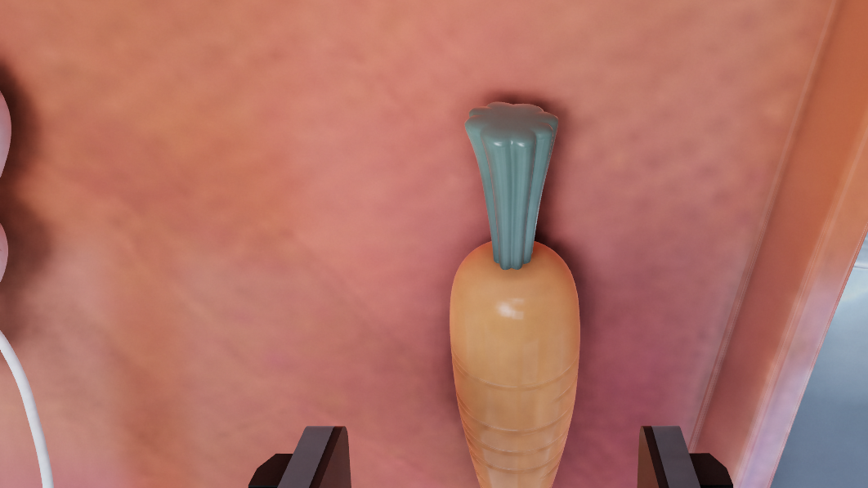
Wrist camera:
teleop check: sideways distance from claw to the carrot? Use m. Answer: 0.001 metres left
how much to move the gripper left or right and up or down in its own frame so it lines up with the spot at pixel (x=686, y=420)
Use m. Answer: 0.049 metres right; 0.029 metres down
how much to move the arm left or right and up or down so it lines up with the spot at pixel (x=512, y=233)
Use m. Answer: 0.003 metres right; 0.035 metres up
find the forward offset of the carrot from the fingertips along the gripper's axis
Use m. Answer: approx. 0.038 metres
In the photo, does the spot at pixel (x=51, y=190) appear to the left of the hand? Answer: yes
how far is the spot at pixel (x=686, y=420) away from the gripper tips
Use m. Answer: approx. 0.096 metres
